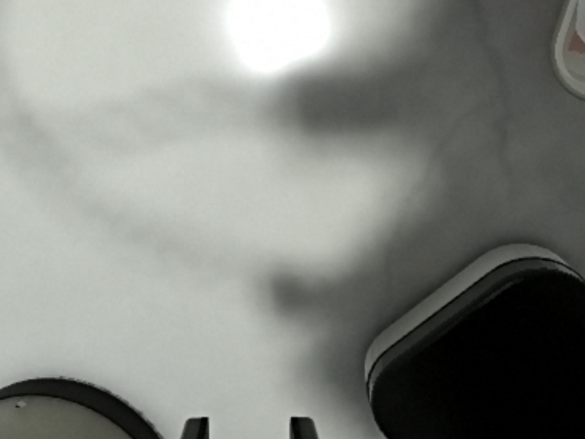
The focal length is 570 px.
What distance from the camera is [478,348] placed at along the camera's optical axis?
319mm

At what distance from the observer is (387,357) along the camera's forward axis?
0.336 metres

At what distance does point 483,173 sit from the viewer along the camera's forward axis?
13.31 inches

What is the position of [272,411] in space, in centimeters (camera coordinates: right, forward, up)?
(-1.4, 39.1, -12.6)

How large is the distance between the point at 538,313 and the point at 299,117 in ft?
0.552

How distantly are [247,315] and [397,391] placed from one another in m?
0.103

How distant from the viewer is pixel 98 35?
333mm

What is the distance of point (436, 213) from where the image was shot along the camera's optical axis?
346 mm

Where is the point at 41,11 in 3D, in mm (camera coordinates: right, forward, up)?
(-156, 332, 130)

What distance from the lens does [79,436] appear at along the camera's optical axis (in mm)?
346

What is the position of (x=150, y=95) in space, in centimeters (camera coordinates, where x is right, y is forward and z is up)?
(-8.9, 34.1, 7.8)

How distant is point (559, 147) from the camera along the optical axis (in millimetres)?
331

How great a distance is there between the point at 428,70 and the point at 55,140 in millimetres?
236

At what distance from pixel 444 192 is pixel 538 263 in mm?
63

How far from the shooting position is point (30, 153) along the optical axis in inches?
14.06

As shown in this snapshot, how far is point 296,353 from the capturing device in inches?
14.90

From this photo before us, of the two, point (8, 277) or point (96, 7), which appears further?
point (8, 277)

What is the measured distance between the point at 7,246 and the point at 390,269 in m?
0.255

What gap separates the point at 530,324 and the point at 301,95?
6.98 inches
